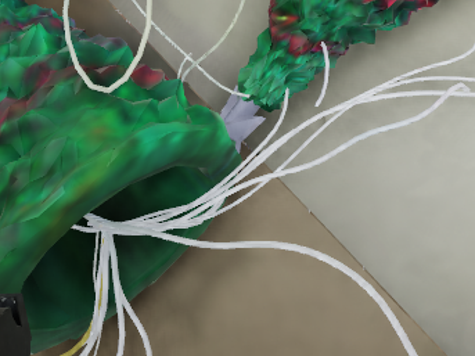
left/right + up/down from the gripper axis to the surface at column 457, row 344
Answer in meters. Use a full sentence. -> To center the surface at column 457, row 344 on the tool axis, the gripper moves 0.063 m to the right and 0.120 m down.
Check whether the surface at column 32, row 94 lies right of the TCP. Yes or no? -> No
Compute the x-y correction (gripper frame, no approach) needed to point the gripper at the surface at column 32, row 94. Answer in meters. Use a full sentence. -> The sideways and vertical offset from the gripper's axis to the surface at column 32, row 94 is 0.072 m to the left and 0.016 m down.
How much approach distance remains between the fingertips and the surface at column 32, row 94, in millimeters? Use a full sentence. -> The forward distance from the fingertips along the tool axis to the surface at column 32, row 94 is 101 mm.
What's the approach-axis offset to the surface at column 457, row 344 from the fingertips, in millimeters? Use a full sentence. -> The fingertips would draw level with the surface at column 457, row 344 after a forward move of 109 mm.
